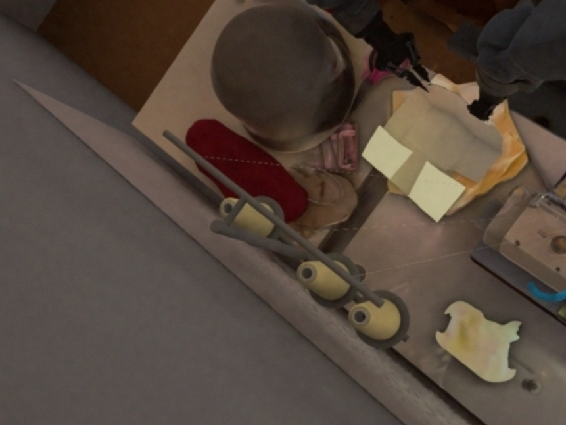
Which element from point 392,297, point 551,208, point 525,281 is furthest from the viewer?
point 525,281

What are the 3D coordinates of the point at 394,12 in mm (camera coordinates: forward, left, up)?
(2186, -388, 700)

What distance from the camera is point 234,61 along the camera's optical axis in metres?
1.26

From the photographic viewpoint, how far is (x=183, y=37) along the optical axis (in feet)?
8.28

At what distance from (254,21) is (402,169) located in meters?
0.44

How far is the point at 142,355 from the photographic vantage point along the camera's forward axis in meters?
0.57

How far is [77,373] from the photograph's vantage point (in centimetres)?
46.8

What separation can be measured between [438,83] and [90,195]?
2.603 feet

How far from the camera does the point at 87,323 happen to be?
553 millimetres

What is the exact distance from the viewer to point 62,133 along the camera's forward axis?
121.3cm

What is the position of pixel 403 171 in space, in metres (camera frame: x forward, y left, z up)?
(1.327, -0.255, 0.087)

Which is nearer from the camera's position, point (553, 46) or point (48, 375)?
point (48, 375)

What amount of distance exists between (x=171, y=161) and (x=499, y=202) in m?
1.03

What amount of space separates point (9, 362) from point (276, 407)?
31.8 centimetres

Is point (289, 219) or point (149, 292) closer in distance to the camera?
point (149, 292)

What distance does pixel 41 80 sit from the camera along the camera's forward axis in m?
1.65

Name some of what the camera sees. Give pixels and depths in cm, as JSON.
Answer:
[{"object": "pink handled scissors", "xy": [365, 89], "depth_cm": 142.0}, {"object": "large rounded dome", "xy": [260, 49], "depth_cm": 124.1}, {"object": "large fabric panel", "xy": [429, 122], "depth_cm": 130.8}, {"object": "thread cone", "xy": [373, 325], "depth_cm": 87.2}]

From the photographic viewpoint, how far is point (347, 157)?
1398 mm
